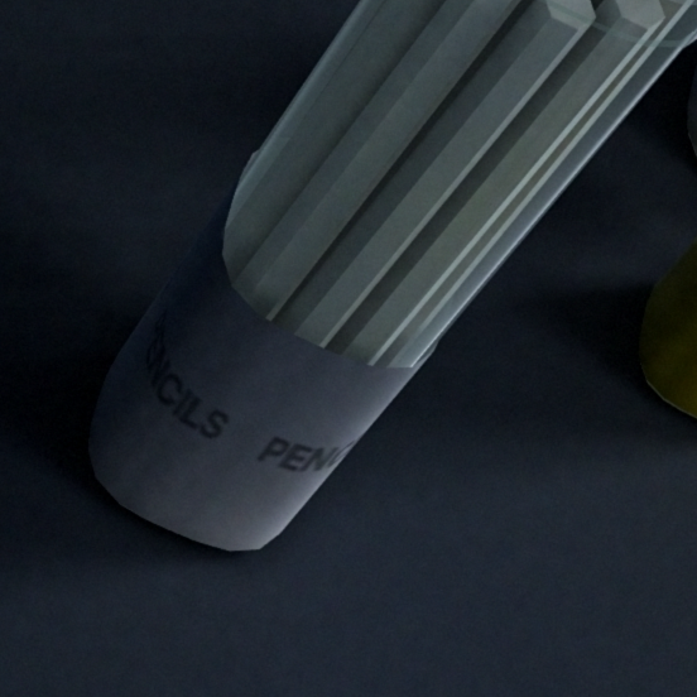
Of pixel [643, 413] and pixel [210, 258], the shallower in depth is pixel [210, 258].
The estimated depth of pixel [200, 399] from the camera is 23.1 in.
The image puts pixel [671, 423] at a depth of 26.5 in.
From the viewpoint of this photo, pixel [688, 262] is 26.3 in away.
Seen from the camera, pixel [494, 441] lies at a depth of 25.8 in.
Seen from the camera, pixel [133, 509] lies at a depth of 24.2 in.
